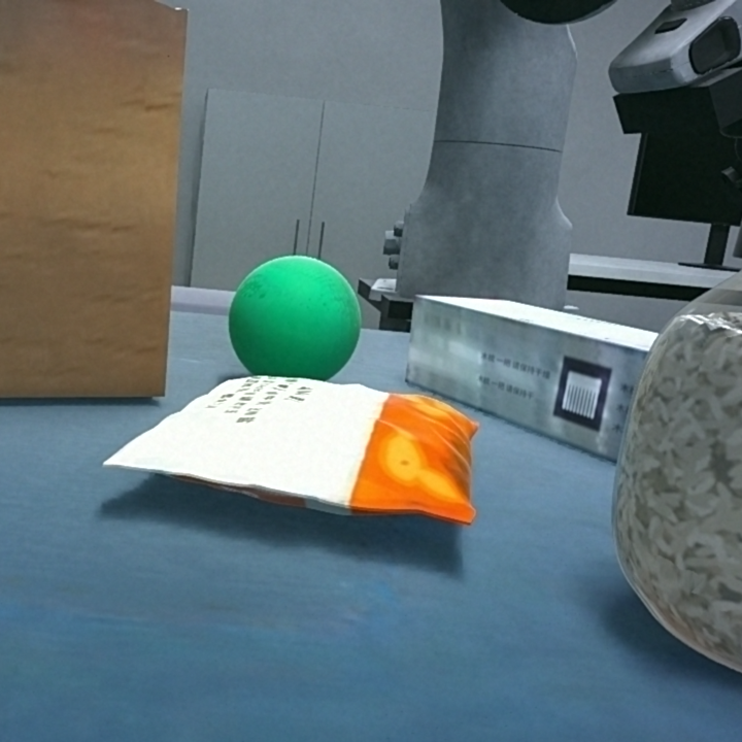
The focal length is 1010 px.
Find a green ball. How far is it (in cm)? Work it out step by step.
Location: (288, 315)
Edges: (229, 311), (360, 323)
Size in the image = √((360 - 229)² + (323 - 311)²) = 132 px
Real size ≈ 6.1 cm
Distance = focal length × real size / size in the image = 1010 × 6.1 / 132 = 46.7 cm
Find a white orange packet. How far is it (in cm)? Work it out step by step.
Location: (326, 431)
Edges: (151, 428), (471, 462)
Size in the image = √((471 - 151)² + (462 - 428)²) = 322 px
Real size ≈ 9.5 cm
Distance = focal length × real size / size in the image = 1010 × 9.5 / 322 = 29.8 cm
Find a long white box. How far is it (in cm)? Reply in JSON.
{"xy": [497, 344], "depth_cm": 46.8}
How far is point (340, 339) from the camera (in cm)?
45.9
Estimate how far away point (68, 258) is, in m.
0.39
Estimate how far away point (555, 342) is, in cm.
43.2
